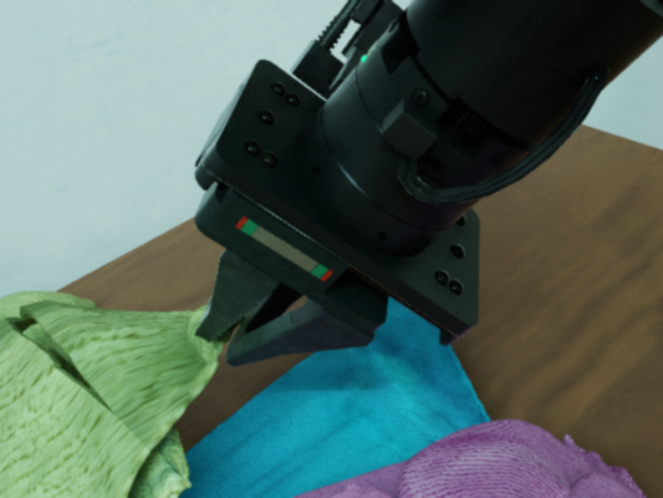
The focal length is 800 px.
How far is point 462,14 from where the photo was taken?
205mm

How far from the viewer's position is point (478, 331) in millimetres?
480

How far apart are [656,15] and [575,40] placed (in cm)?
2.0

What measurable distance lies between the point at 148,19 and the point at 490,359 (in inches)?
13.01

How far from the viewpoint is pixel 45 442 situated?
0.285 metres

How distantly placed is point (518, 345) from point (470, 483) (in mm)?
167

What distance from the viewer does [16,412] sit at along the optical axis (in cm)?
29.3

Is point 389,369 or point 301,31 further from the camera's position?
point 301,31

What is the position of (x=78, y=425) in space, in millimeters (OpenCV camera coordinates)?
(-89, 62, 284)

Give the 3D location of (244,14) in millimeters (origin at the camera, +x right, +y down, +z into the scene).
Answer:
(-66, -178, 609)

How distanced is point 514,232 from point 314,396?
0.651ft

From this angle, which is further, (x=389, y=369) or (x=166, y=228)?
(x=166, y=228)

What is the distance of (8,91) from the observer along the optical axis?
0.521 metres

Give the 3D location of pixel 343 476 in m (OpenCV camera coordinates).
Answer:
(0.006, 0.113, 0.398)

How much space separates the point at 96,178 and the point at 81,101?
0.191 ft

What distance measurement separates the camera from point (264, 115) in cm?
25.4

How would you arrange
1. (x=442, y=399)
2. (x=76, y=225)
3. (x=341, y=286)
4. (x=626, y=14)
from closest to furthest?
(x=626, y=14), (x=341, y=286), (x=442, y=399), (x=76, y=225)

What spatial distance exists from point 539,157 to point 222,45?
17.51 inches

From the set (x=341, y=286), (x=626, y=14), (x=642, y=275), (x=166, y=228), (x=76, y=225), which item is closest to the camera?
(x=626, y=14)

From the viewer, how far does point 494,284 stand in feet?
1.682

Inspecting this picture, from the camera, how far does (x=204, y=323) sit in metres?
0.294

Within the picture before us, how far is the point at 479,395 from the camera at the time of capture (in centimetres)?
43.9
